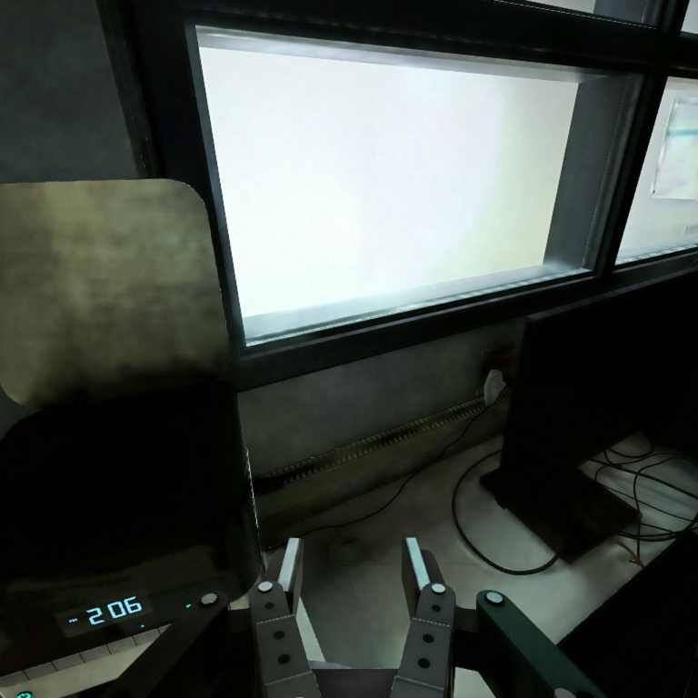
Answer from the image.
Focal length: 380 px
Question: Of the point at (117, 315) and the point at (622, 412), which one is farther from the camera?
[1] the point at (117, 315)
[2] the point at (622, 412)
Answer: [2] the point at (622, 412)

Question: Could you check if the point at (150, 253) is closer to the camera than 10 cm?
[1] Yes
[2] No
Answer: [2] No

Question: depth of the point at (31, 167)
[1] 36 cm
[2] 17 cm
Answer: [1] 36 cm

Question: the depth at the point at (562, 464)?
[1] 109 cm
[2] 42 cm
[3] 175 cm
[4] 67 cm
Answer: [4] 67 cm

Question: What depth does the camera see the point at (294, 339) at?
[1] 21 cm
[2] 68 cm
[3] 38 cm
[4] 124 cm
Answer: [2] 68 cm

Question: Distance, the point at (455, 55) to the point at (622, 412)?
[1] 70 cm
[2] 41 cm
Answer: [1] 70 cm

